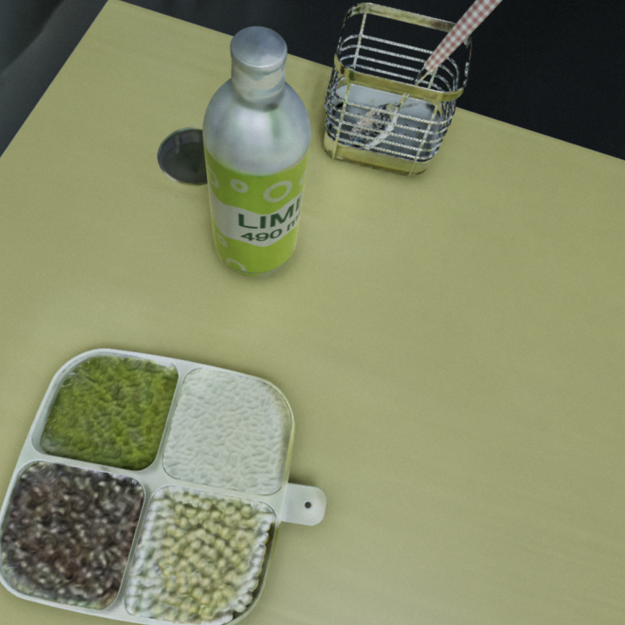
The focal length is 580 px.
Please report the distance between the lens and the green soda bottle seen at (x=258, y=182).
13.5 inches.

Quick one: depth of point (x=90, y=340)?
16.7 inches.

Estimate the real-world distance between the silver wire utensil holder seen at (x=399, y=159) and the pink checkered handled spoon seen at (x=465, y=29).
4.3 inches.

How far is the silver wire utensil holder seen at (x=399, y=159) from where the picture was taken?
19.4 inches.

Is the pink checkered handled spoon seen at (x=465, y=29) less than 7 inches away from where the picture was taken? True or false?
False.

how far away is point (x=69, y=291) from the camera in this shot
17.2 inches.

